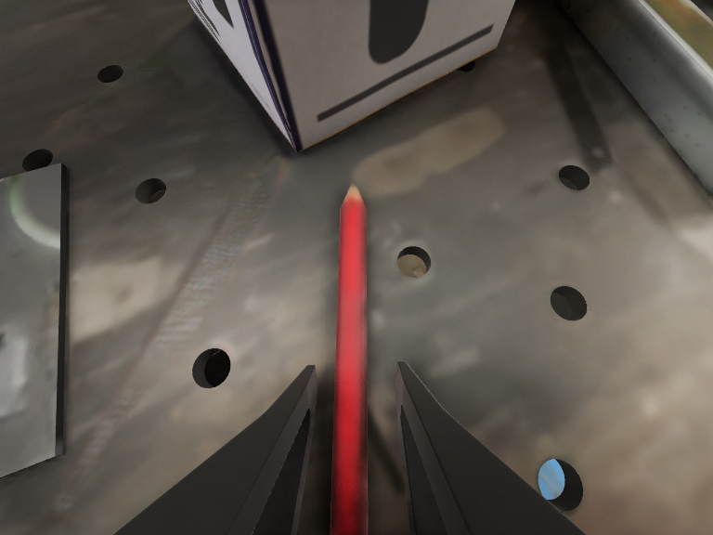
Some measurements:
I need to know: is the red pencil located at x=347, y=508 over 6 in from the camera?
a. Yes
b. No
b.
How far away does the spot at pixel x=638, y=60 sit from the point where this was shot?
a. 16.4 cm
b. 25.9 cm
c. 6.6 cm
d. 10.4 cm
a.
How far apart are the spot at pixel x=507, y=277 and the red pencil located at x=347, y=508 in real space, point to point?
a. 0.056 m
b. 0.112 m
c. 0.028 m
b.
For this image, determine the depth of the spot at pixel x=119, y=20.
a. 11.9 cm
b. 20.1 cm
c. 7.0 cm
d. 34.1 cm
b.
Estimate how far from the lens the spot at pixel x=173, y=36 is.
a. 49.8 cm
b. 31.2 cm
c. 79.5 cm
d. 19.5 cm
d.
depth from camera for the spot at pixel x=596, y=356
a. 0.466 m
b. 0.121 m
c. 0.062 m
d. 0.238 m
b.
